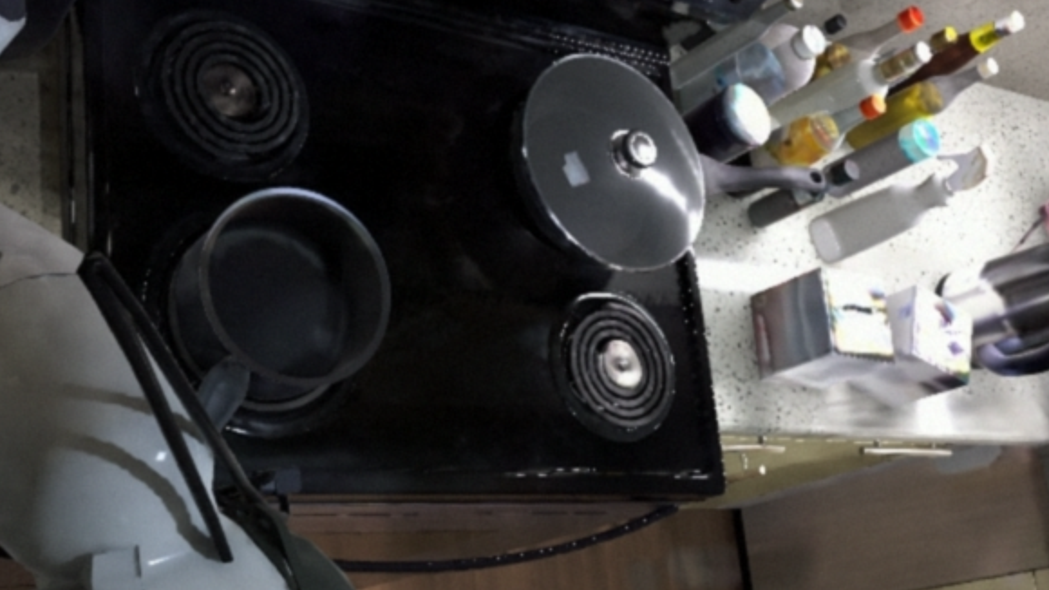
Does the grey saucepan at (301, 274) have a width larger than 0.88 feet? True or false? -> false
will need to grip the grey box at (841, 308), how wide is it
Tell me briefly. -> Measured across, the grey box at (841, 308) comes to 0.6 feet.
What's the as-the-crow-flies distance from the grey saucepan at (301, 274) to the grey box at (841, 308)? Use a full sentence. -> A string stretched from the grey saucepan at (301, 274) to the grey box at (841, 308) would measure 2.4 feet.
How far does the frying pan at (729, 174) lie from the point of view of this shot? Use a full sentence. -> In camera coordinates, the frying pan at (729, 174) has a depth of 5.7 feet.
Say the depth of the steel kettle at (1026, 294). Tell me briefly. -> The depth of the steel kettle at (1026, 294) is 6.6 feet.
